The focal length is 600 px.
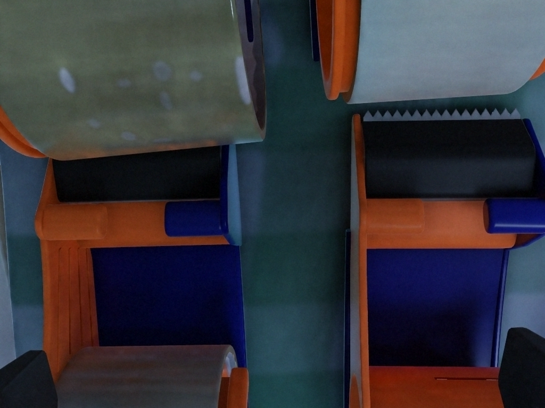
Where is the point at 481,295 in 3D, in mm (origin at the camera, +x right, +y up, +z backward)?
(77, -34, -222)

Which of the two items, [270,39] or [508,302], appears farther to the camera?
[508,302]

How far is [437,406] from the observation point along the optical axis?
0.176m

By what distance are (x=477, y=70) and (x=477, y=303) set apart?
118 mm

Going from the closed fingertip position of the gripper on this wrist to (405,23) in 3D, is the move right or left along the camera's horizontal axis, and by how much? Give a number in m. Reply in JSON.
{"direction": "right", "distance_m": 0.026}

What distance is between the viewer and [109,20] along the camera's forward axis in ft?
0.374

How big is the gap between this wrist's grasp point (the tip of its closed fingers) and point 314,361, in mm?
129

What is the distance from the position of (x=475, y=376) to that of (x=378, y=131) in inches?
3.27

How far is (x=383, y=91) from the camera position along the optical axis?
0.455 ft

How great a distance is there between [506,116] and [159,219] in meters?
0.118

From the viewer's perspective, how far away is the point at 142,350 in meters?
0.198

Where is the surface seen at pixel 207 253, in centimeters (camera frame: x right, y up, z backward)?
(-2.3, -1.8, -21.8)

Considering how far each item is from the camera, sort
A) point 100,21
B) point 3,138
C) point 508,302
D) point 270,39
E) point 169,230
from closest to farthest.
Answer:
point 100,21
point 3,138
point 169,230
point 270,39
point 508,302

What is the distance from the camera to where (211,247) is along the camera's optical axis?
21.6 cm

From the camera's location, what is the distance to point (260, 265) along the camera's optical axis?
0.226 meters

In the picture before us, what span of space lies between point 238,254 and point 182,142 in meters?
0.081

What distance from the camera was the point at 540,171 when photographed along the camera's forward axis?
0.180 metres

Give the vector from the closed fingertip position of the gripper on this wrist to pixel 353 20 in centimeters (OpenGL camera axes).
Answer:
(1.6, 6.8, -0.8)

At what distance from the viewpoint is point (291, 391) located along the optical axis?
243 mm

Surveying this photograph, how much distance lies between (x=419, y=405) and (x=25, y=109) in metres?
0.133

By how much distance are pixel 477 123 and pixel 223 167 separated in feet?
0.272

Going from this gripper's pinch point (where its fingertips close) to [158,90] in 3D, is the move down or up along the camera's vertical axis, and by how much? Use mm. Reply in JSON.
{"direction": "up", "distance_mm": 54}

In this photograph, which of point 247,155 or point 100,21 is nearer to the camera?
point 100,21

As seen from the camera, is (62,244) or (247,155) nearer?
(62,244)

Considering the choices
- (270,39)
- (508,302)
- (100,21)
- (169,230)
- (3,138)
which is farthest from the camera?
(508,302)

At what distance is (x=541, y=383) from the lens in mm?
97

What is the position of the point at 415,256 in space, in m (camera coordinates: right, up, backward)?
(0.052, -0.019, -0.218)
